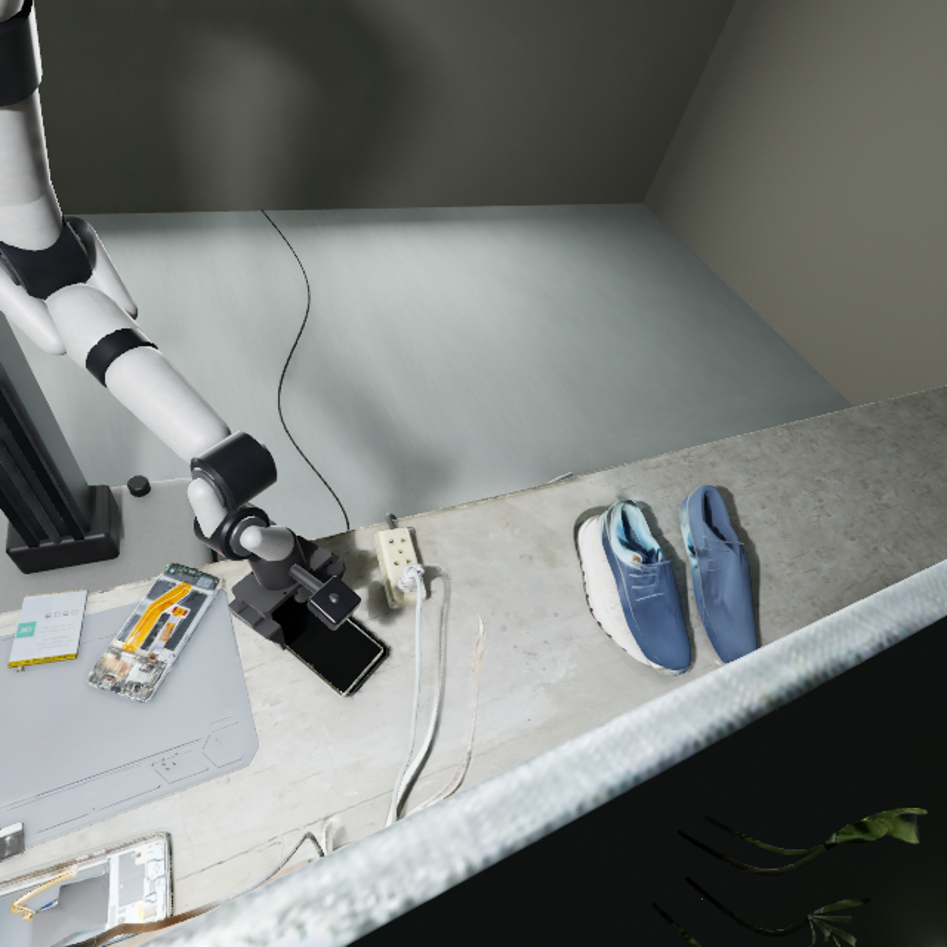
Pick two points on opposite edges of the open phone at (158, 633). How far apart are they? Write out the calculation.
True span ≈ 7.9 cm
Edge pixels: (130, 616), (183, 649)
Span in pixels = sqrt((183 - 130)^2 + (649 - 616)^2) = 62 px
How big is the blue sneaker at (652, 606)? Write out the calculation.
True span ≈ 26.8 cm
Edge pixels: (620, 500), (674, 676)
Span in pixels = sqrt((674 - 620)^2 + (676 - 500)^2) = 184 px
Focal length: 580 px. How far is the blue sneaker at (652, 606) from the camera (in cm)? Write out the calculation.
Distance = focal length * true span / span in pixels = 580 * 26.8 / 184 = 84.5 cm
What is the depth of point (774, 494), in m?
1.11
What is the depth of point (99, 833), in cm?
58.1
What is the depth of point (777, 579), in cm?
98.3
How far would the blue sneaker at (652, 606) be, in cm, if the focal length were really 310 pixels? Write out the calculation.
Distance = focal length * true span / span in pixels = 310 * 26.8 / 184 = 45.2 cm
